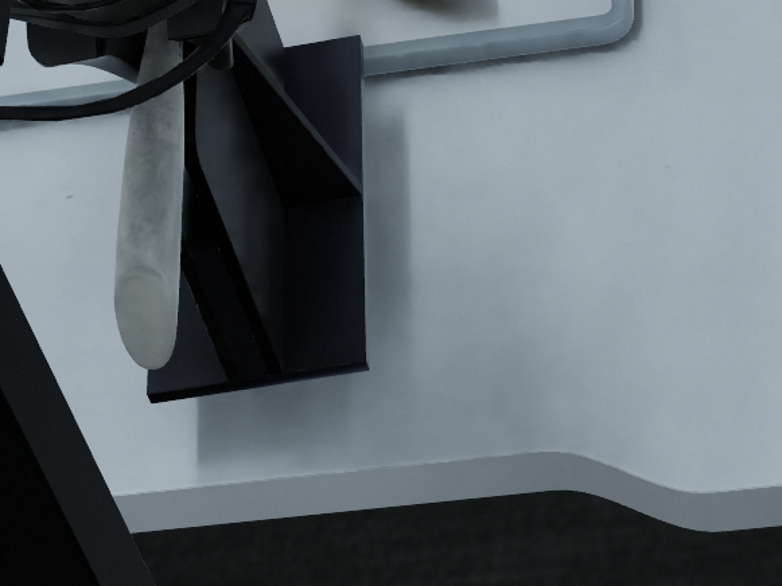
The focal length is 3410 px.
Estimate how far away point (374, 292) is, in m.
1.256
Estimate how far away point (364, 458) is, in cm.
120.6
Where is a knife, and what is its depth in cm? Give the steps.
Position in the image: (151, 149)
Opposite edges: (117, 224), (181, 226)
Span in pixels = √((181 - 117)² + (226 - 224)²) = 64 px
True span ≈ 2.0 cm
Distance from the camera = focal length × true span / span in pixels = 3410 × 2.0 / 64 = 106.6 cm
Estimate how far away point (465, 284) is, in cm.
124.8
